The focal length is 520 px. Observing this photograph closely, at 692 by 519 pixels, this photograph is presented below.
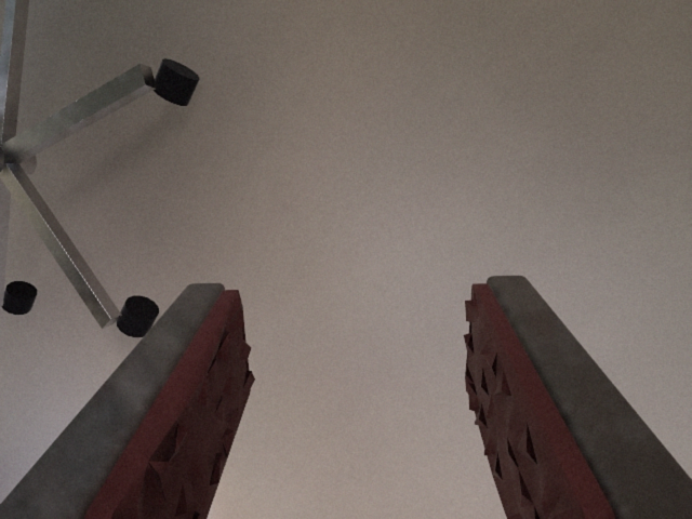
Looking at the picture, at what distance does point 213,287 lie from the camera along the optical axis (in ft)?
0.23

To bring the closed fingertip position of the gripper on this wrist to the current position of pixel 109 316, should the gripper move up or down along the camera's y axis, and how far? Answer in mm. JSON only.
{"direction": "down", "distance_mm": 71}

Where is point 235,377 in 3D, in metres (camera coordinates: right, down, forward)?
(-0.014, 0.015, 0.068)

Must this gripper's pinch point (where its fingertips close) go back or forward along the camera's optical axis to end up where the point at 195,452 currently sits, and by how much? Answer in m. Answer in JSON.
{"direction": "back", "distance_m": 0.023}

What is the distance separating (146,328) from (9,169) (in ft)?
1.02

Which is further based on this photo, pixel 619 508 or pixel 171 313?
pixel 171 313

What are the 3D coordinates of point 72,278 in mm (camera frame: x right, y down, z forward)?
(-401, 28, 766)

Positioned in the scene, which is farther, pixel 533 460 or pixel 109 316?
pixel 109 316

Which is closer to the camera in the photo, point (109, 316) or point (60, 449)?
point (60, 449)

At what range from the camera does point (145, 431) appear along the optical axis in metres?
0.04

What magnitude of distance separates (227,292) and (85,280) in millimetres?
775

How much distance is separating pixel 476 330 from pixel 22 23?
0.96m

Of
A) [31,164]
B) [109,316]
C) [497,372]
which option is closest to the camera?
[497,372]

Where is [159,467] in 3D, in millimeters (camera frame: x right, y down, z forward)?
(-15, 17, 43)

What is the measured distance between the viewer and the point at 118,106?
2.295ft

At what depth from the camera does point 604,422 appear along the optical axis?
42 millimetres

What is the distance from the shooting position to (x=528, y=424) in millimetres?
45

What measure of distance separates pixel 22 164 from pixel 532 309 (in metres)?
0.91

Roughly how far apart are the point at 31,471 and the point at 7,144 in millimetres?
893

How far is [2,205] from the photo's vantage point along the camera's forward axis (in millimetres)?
825

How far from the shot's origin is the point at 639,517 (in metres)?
0.03

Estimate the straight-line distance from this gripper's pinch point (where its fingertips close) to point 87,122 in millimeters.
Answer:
765

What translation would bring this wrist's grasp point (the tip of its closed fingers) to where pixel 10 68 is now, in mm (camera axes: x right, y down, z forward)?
(-506, -298, 707)

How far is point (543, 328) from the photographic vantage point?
0.06 metres

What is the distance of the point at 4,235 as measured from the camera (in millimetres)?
862

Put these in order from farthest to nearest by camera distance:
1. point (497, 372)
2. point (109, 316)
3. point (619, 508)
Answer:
point (109, 316) > point (497, 372) > point (619, 508)

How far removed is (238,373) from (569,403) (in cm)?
4.2
